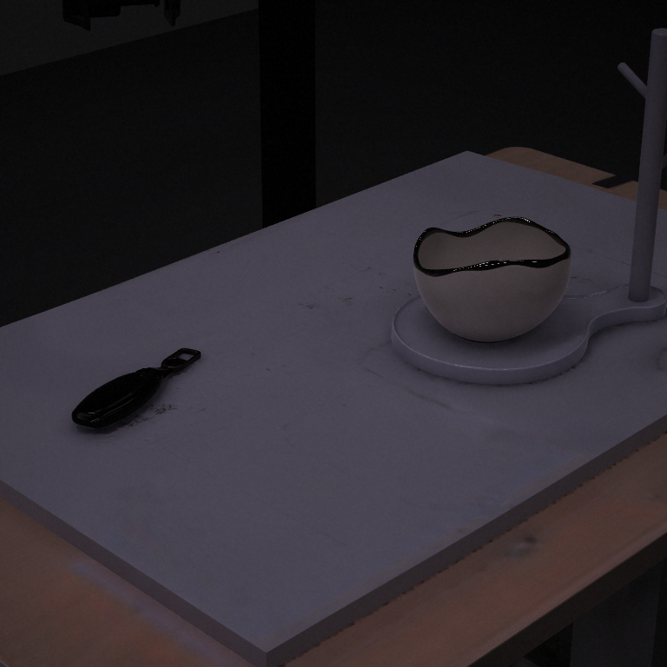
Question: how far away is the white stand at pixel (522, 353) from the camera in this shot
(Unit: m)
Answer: 1.41 metres

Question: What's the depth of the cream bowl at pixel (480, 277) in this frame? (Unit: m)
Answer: 1.36 metres

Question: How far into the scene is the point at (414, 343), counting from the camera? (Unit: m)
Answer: 1.42 metres

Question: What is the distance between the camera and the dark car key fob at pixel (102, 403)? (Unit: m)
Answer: 1.32 metres

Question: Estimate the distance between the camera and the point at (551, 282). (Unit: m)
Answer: 1.38 metres

